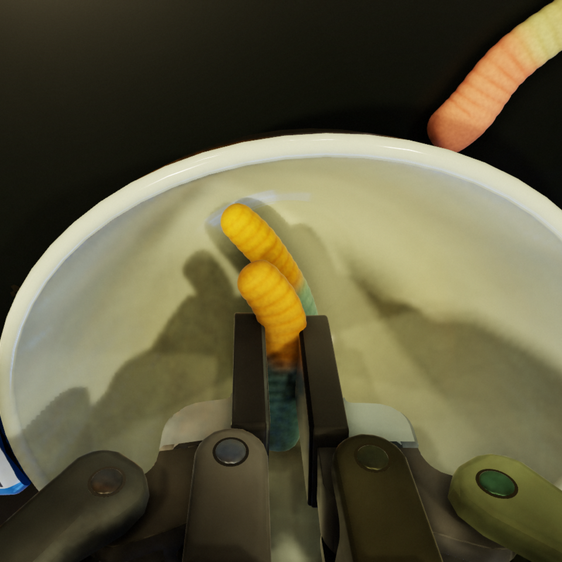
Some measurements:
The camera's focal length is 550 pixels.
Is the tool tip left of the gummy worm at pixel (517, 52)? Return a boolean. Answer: True
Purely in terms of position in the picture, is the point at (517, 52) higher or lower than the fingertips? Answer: In the picture, the point at (517, 52) appears higher than the fingertips.
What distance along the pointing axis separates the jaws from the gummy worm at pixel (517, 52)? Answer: 1 inch.
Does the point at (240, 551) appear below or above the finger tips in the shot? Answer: In the shot, the point at (240, 551) is below the finger tips.
